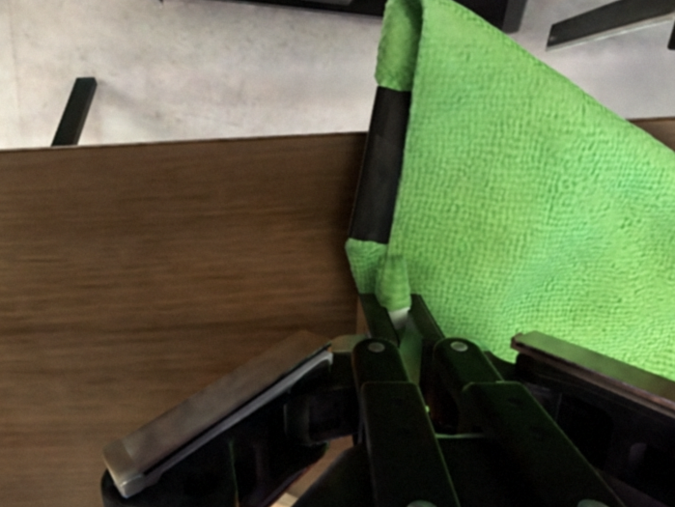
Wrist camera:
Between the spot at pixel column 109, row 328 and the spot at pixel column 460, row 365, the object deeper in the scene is the spot at pixel column 109, row 328.
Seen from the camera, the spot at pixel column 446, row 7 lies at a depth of 14 cm.
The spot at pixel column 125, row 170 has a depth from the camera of 16 cm.
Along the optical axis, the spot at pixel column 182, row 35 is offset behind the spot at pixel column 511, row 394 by 69 cm.
